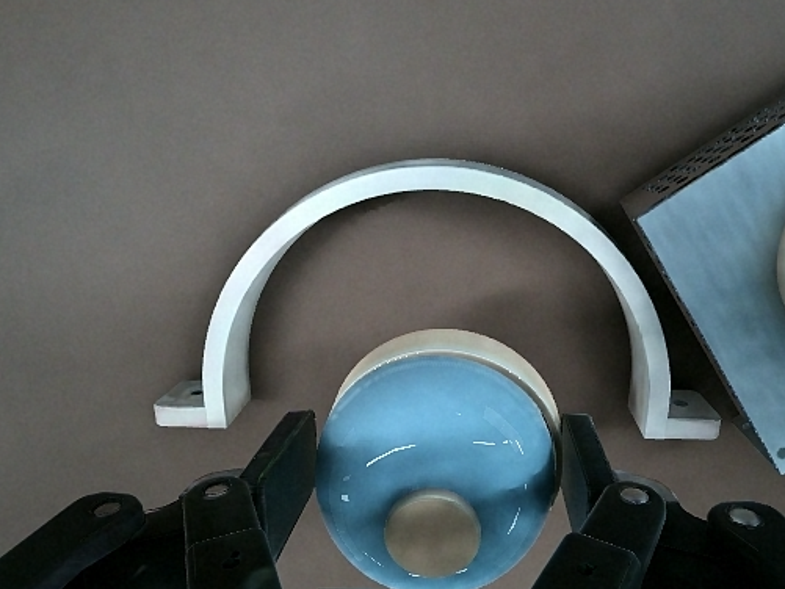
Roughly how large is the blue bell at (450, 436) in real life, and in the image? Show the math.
Real span ≈ 6.4 cm
Opposite edges: (388, 587), (492, 338)
Apparent span = √((492 - 388)² + (587 - 338)²) = 270 px
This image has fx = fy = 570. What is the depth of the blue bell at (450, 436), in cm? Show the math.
Depth = focal length × real span / apparent span = 570 × 6.4 / 270 = 13.5 cm
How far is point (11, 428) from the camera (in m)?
0.23
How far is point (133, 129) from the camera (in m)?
0.20
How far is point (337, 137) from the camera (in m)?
0.20
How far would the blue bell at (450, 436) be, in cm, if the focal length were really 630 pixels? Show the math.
Depth = focal length × real span / apparent span = 630 × 6.4 / 270 = 14.9 cm
